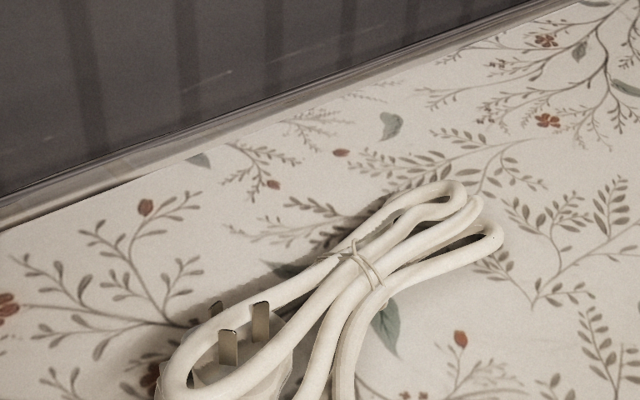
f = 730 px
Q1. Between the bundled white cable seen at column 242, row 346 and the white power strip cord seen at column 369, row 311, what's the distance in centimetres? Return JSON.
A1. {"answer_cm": 4.9}

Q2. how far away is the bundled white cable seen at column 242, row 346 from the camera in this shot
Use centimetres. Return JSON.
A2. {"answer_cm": 26.1}

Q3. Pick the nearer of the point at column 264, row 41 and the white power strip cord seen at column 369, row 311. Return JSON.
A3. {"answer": "white power strip cord seen at column 369, row 311"}

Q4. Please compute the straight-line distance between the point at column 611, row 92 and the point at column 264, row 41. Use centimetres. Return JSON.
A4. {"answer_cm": 21.1}

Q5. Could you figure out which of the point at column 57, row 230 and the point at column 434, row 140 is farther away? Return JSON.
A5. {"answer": "point at column 434, row 140"}

